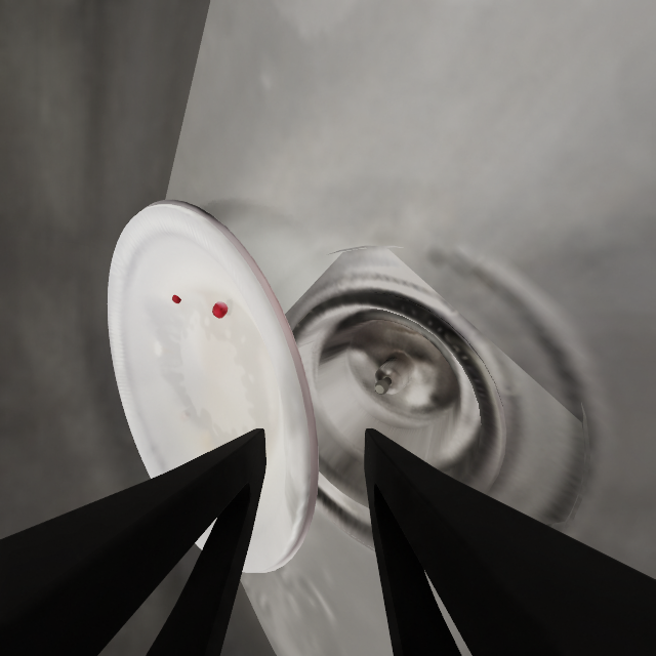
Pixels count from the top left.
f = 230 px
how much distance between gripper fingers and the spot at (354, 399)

roughly 64 mm

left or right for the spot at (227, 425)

left

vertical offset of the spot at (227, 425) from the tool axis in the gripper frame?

down by 21 mm

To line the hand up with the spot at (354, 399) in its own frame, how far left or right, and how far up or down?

right by 19 mm and down by 14 mm

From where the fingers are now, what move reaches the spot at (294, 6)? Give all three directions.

left by 6 mm, up by 132 mm and forward by 19 mm

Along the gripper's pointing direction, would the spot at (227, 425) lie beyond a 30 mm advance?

yes

